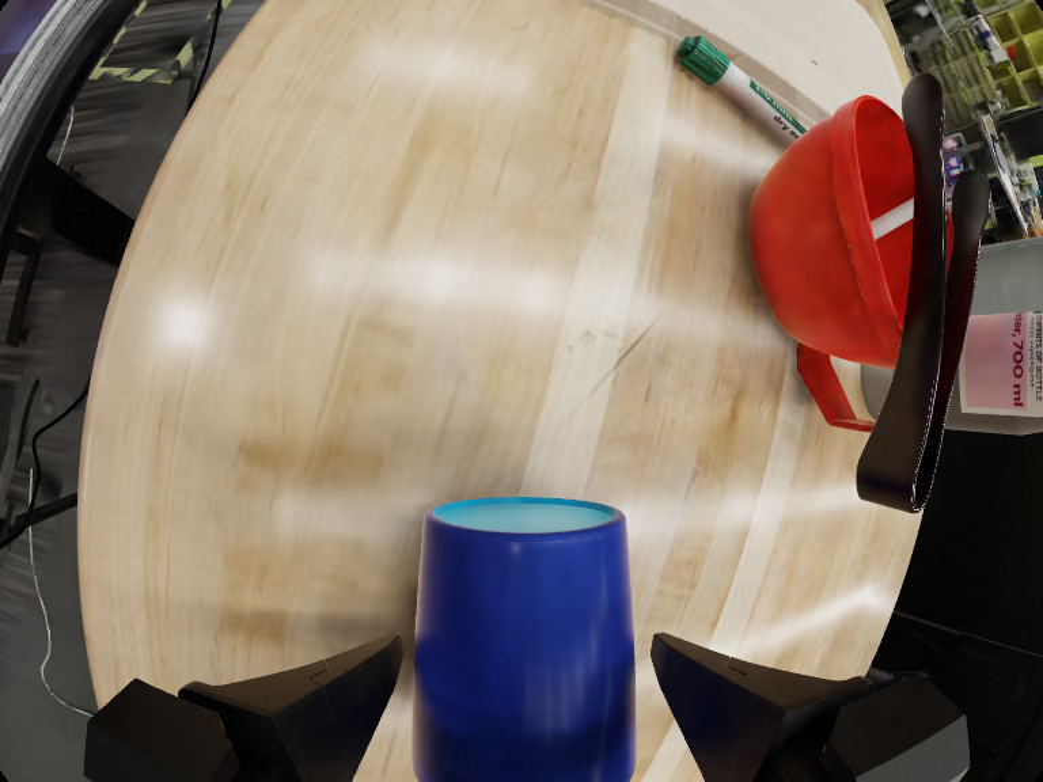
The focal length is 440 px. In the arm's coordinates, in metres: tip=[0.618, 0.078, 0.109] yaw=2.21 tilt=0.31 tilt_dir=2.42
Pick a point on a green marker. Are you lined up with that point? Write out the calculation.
Green marker: at (754, 101)
Spot straight below the gripper: (502, 607)
Offset right in the image ≈ 0.141 m
Offset up in the image ≈ 0.249 m
Image right, in the arm's axes = (cos(yaw), sin(yaw)) = (cos(2.21), sin(2.21)) = (-0.597, 0.803)
Image up, in the arm's axes = (-sin(yaw), cos(yaw)) = (-0.803, -0.597)
Move = offset right × image right + offset up × image up = 0.141 × (-0.597, 0.803) + 0.249 × (-0.803, -0.597) = (-0.284, -0.035) m
Goal = tip + move = (0.618, 0.078) + (-0.284, -0.035) = (0.334, 0.043) m
Length of the move = √((-0.284)² + (-0.035)²) = 0.286 m
Lined up (within 0.02 m)? 0.286 ≥ 0.02, so no
